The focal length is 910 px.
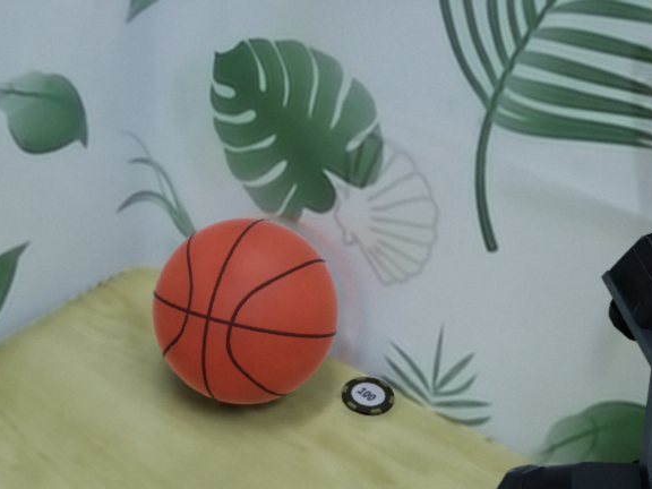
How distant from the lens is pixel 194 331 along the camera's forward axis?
589mm

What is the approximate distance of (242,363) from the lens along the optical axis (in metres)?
0.589

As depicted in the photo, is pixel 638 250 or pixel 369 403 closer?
pixel 638 250

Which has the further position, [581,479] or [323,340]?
[323,340]

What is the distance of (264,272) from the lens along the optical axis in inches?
23.25

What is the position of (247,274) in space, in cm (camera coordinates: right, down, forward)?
(-5.1, 1.9, 58.8)

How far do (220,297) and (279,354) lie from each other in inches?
2.12

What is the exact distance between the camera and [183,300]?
1.946 feet

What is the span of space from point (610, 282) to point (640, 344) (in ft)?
0.081

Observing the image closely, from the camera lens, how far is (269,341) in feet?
1.925

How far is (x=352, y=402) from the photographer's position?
667 millimetres

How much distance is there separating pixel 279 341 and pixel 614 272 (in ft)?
1.022

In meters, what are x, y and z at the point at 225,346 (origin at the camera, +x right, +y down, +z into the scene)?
(-0.064, 0.066, 0.585)

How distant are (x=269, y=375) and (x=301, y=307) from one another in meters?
0.049

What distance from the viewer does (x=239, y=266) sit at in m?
0.590

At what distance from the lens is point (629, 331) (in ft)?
1.018

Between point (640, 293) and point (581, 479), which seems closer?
point (581, 479)

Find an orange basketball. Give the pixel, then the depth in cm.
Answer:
[231, 298], 58.3 cm
